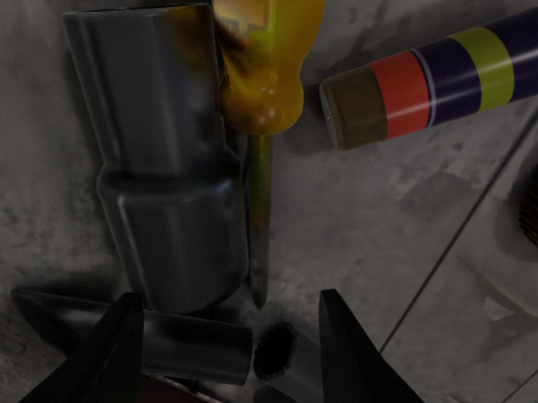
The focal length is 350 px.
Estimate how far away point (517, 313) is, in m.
0.17
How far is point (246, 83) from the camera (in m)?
0.08
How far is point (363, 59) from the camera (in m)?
0.11
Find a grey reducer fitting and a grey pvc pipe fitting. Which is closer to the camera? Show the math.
Grey reducer fitting: pixel (161, 162), depth ≈ 8.4 cm
Grey pvc pipe fitting: pixel (286, 349), depth ≈ 17.7 cm
Depths: 8.4 < 17.7
Closer to the camera: grey reducer fitting
